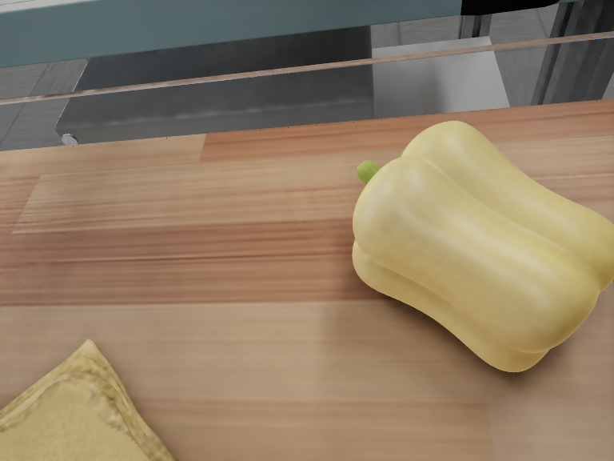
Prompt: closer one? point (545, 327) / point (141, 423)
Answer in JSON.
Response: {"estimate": "point (545, 327)"}

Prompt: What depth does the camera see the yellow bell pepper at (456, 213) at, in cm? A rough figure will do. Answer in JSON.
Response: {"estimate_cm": 11}

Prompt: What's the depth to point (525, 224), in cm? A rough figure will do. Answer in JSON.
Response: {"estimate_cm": 11}

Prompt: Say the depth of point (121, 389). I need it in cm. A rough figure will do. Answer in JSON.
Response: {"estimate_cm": 14}

